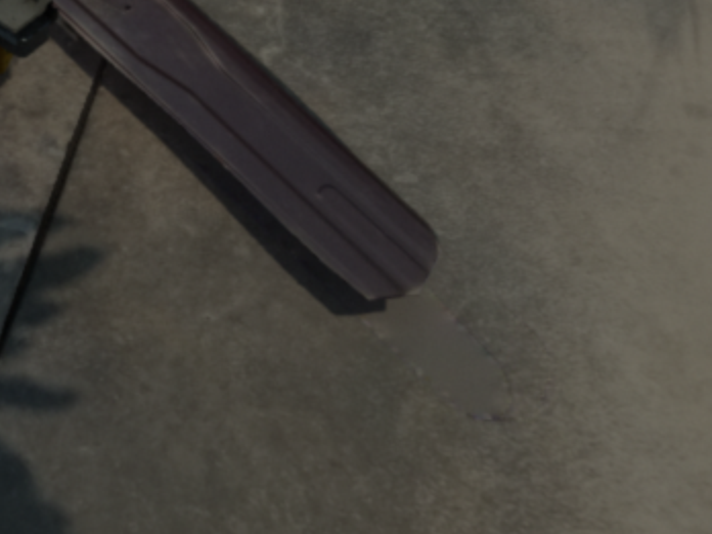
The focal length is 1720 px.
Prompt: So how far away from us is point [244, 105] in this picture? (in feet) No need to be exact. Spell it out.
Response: five feet

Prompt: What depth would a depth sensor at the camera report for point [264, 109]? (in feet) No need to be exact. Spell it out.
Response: five feet

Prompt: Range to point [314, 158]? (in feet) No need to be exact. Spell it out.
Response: five feet

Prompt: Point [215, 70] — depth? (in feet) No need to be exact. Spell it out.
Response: five feet

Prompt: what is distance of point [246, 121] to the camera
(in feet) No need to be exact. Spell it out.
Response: five feet

